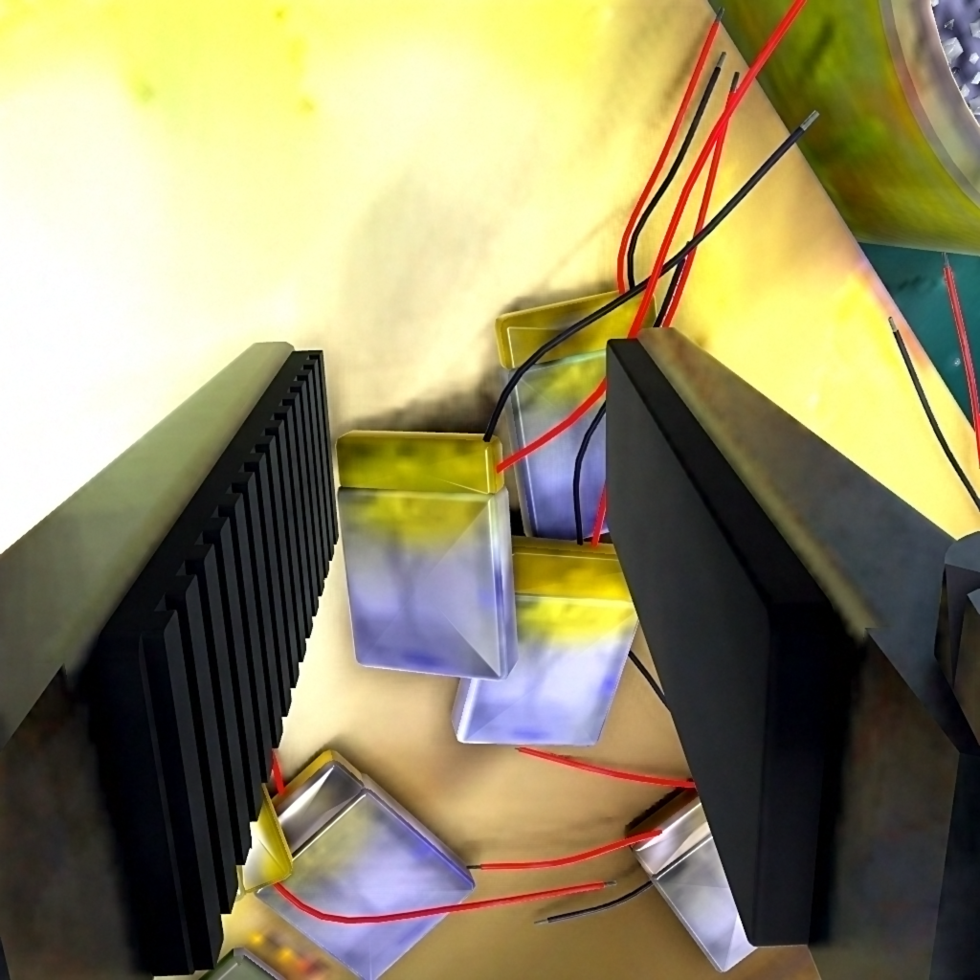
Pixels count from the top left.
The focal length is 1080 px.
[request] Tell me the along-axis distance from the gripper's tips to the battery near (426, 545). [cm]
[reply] Something like 0.7 cm.
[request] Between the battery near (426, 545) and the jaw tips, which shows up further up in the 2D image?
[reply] In the 2D image, the jaw tips appear further up.
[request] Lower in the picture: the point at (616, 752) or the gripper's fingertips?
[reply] In the picture, the point at (616, 752) appears lower than the gripper's fingertips.
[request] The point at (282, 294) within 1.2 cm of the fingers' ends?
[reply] nope
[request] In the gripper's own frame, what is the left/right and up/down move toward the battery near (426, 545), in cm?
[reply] It's 0.5 cm left and 1.5 cm down in the gripper's frame.
